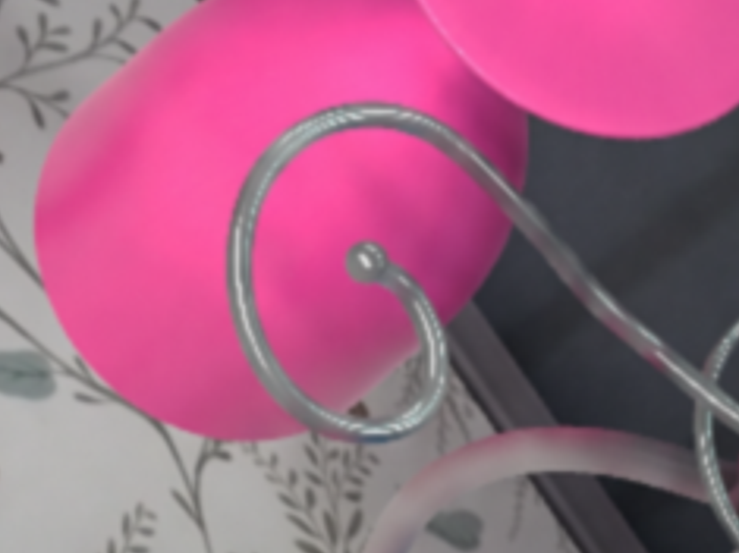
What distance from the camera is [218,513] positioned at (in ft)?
3.205

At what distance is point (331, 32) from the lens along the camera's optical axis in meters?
0.666

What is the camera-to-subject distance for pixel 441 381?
575 mm

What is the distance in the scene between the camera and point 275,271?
2.227ft

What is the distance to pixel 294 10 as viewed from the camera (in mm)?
674

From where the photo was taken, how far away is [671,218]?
1.042m

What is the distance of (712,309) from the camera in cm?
104.4

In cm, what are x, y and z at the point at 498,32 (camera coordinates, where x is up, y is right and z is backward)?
(3.9, 2.1, -59.6)

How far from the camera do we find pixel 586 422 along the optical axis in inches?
42.78

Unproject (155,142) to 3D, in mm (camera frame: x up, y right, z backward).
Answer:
(25, -40, -687)

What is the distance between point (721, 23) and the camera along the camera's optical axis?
0.615 meters
